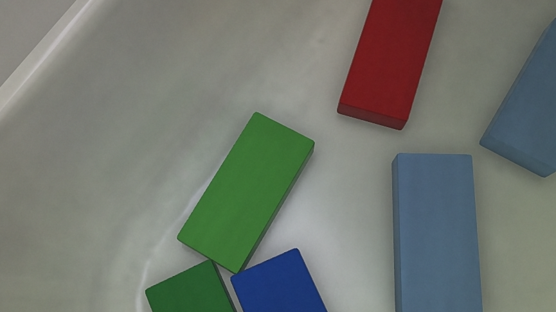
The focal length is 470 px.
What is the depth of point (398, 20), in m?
0.135
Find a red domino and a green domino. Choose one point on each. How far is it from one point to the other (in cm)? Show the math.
Red domino: at (366, 89), depth: about 13.0 cm
Green domino: at (246, 203), depth: about 12.5 cm
Difference in the image plane: about 4.6 cm
Depth difference = 13.0 - 12.5 = 0.5 cm
Total distance = sqrt(difference in the image plane^2 + depth difference^2) = sqrt(4.6^2 + 0.5^2) = 4.6 cm
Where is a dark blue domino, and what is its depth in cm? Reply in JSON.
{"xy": [284, 300], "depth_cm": 11.8}
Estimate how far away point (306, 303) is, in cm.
11.7
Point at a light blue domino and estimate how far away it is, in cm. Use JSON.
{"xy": [441, 190], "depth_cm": 12.1}
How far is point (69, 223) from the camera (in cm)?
10.8
